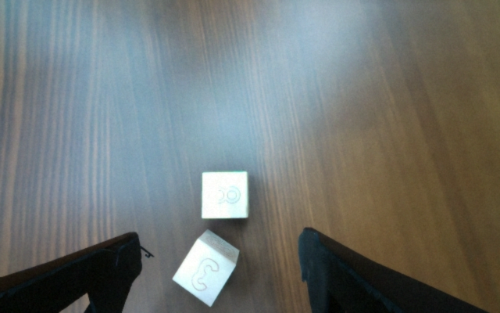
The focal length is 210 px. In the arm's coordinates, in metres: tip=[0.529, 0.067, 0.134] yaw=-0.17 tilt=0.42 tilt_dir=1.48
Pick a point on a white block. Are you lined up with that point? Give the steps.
White block: at (227, 196)
Going straight down, the gripper lands at: (237, 214)
Offset right in the picture: about -0.003 m
Offset up in the picture: about 0.017 m
Picture right, in the arm's axes = (cos(yaw), sin(yaw)) = (cos(-0.17), sin(-0.17)) = (0.986, -0.169)
Picture up, in the arm's axes = (-sin(yaw), cos(yaw)) = (0.169, 0.986)
Move = offset right * picture right + offset up * picture up = -0.003 * (0.986, -0.169) + 0.017 * (0.169, 0.986) = (0.000, 0.017) m
Target = tip + move = (0.529, 0.067) + (0.000, 0.017) = (0.529, 0.084) m
Length of the move = sqrt(0.000^2 + 0.017^2) = 0.017 m
Lined up (within 0.02 m)? 0.017 < 0.02, so yes
